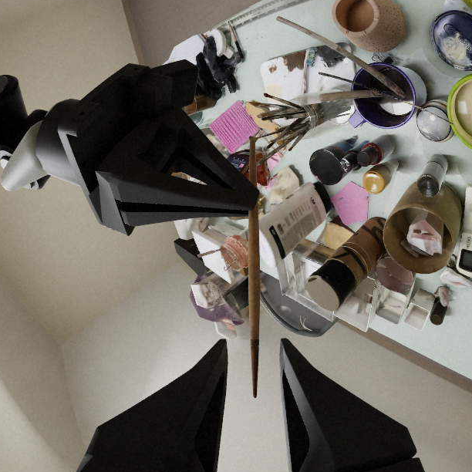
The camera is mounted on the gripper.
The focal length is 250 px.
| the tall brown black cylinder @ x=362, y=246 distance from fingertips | 33 centimetres |
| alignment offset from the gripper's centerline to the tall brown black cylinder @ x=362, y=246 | 18 centimetres right, 4 centimetres down |
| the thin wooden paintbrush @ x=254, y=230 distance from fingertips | 6 centimetres |
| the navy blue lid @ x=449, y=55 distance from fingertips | 40 centimetres |
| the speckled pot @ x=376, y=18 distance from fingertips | 36 centimetres |
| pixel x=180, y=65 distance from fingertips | 21 centimetres |
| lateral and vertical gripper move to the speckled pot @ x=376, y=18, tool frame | 15 centimetres right, 28 centimetres up |
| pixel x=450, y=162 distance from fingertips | 38 centimetres |
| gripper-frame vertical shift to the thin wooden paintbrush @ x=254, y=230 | 4 centimetres up |
